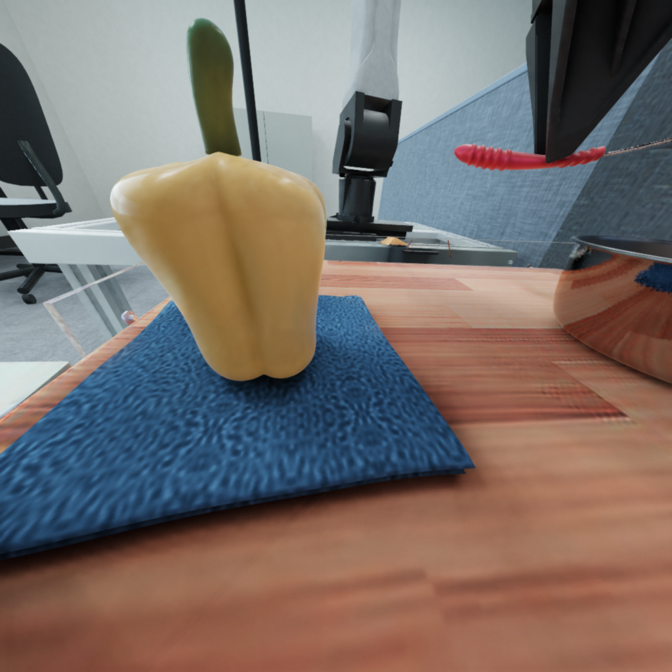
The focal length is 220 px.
The yellow vegetable seen at (269, 250) lies at roughly 44 mm from the camera.
From the camera's viewpoint, the closer of pixel (504, 329) and pixel (647, 333) is pixel (647, 333).
The range from the camera to the fork seen at (524, 159) is 141 mm.
The vector from the yellow vegetable seen at (269, 250) to the fork seen at (524, 159) has a length of 194 mm.
From the viewpoint of this photo, pixel (514, 486) is 56 mm away.
